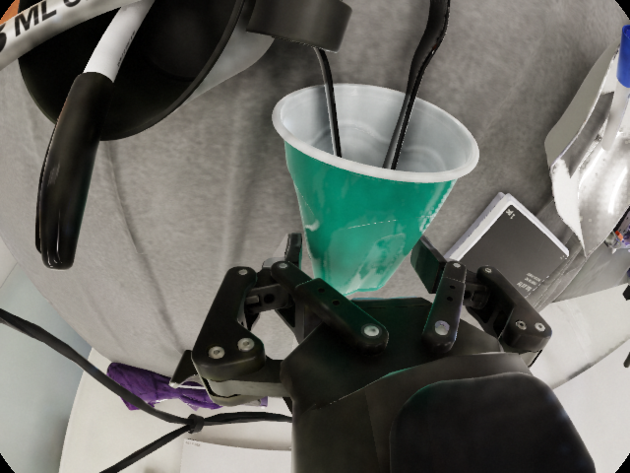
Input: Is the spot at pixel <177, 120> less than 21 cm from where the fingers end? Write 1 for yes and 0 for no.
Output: 1
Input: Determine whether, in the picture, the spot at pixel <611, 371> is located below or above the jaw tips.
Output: below
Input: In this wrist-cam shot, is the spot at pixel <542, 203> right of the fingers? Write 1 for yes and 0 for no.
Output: 1
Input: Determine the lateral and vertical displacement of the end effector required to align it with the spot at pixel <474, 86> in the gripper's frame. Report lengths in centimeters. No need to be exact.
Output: right by 8 cm, then up by 11 cm
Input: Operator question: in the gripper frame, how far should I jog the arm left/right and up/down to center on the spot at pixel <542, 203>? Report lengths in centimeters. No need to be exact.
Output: right by 20 cm, then up by 3 cm
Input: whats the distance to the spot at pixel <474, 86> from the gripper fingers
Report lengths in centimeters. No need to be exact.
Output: approximately 14 cm
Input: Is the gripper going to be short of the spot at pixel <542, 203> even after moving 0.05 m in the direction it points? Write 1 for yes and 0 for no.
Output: 0
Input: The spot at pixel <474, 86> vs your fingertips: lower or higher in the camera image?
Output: higher
